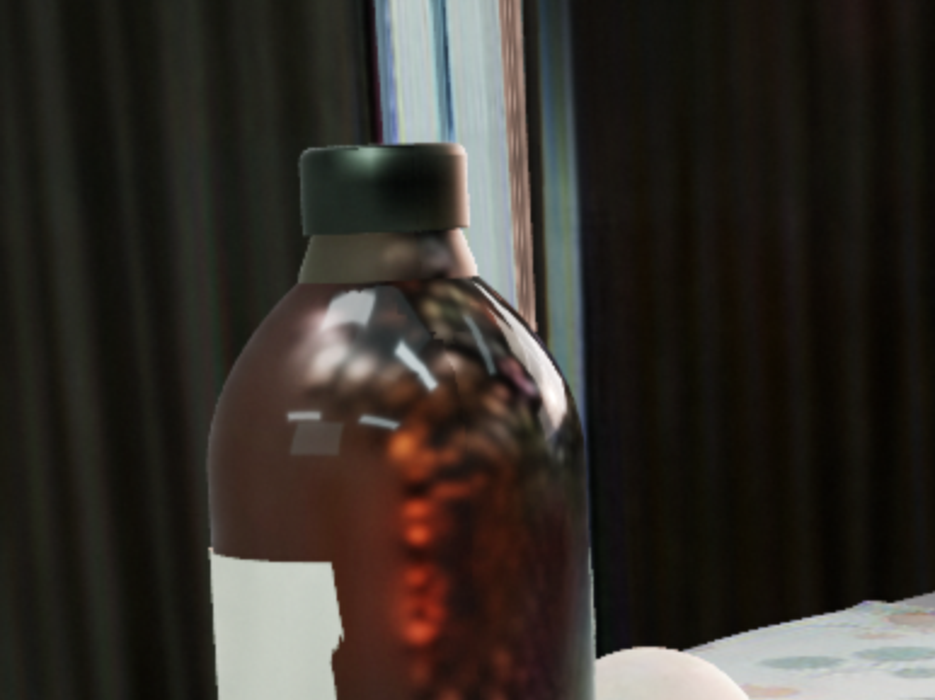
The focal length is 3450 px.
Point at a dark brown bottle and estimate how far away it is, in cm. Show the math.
Position in the image: (337, 439)
Edge pixels: (218, 697), (595, 680)
Size in pixels = √((595 − 218)² + (697 − 680)²) = 377 px
Actual size ≈ 6.3 cm
Depth = focal length × actual size ÷ size in pixels = 3450 × 6.3 ÷ 377 = 57.7 cm
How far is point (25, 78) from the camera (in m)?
1.21
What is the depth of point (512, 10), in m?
1.50
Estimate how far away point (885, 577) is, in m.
1.67
